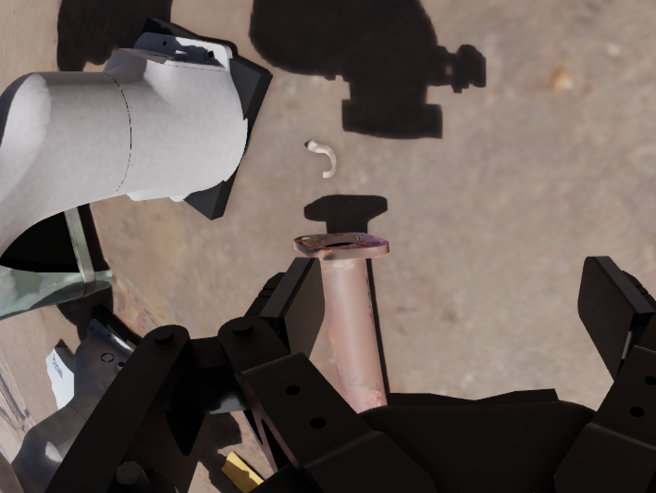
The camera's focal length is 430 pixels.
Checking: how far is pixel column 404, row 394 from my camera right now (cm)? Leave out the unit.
7.6

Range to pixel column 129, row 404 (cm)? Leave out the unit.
7.5

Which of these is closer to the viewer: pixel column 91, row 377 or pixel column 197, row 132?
pixel column 197, row 132

